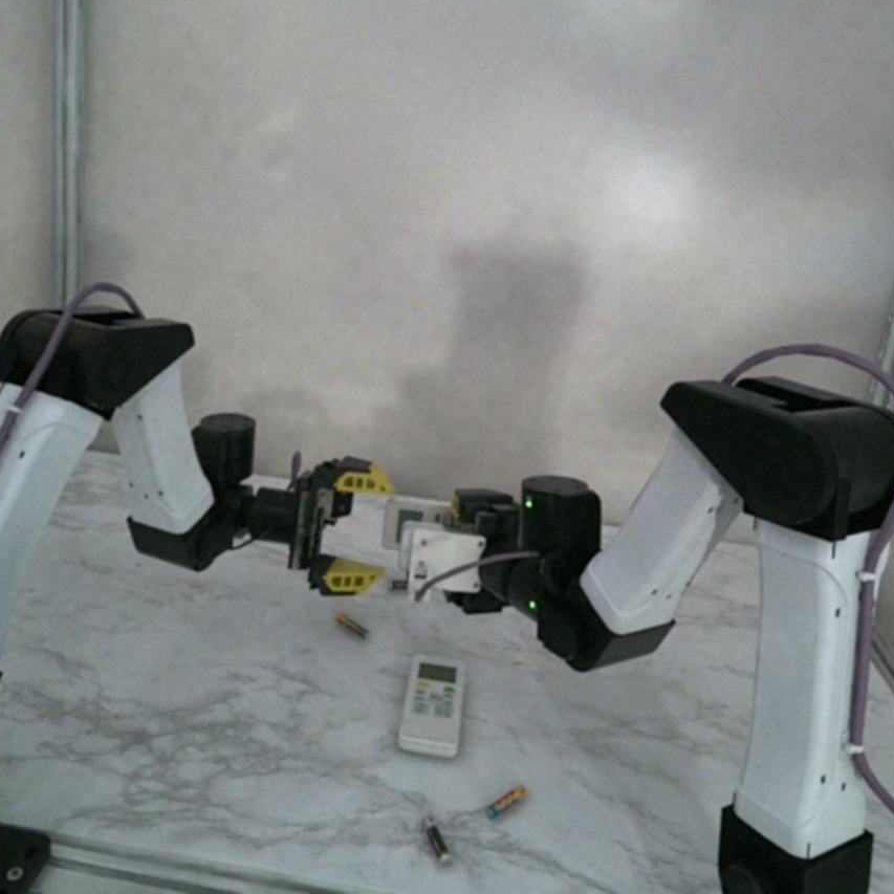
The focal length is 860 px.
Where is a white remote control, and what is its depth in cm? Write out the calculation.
Position in the image: (432, 720)
Edge pixels: (405, 696), (461, 705)
Apparent size = sqrt((461 - 405)^2 + (705 - 696)^2) = 57 px
Real size ≈ 5.4 cm
Distance = focal length * real size / apparent size = 860 * 5.4 / 57 = 81.5 cm
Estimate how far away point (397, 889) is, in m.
0.64
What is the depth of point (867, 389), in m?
1.23
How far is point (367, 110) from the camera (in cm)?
121.7
